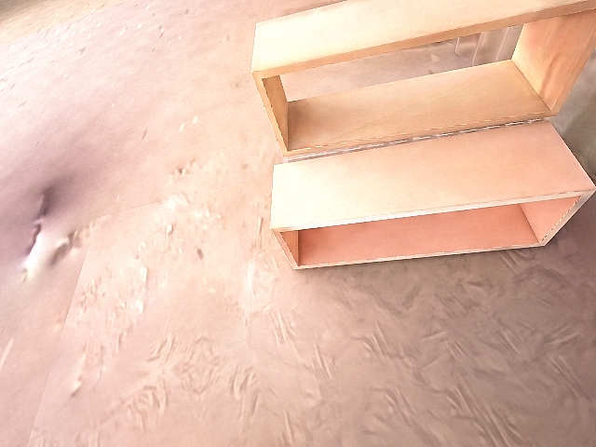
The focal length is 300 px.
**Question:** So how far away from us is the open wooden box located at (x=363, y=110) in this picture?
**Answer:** 0.501 m

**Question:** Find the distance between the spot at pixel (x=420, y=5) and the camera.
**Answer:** 0.372 m

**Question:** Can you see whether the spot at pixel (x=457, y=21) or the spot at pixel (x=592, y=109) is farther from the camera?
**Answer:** The spot at pixel (x=592, y=109)

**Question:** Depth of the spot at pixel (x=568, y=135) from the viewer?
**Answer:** 0.532 m

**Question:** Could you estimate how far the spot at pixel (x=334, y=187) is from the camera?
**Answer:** 0.438 m

